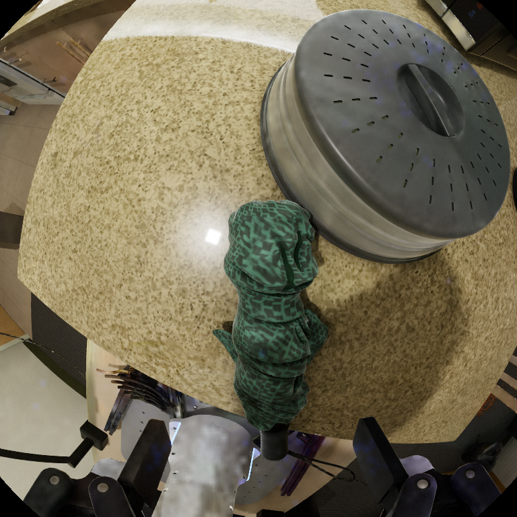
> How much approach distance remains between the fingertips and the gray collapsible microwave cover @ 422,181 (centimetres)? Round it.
4 centimetres.
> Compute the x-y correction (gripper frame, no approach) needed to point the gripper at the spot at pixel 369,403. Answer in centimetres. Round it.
Right: 13 centimetres, then down: 11 centimetres.
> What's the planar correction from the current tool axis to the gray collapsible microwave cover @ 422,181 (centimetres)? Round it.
Right: 10 centimetres, then up: 12 centimetres.
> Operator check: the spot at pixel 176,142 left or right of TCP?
Left.
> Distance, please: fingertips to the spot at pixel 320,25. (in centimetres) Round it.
26 centimetres.
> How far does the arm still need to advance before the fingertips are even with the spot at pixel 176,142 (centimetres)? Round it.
13 centimetres.
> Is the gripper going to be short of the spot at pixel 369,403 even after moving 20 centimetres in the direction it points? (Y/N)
N.
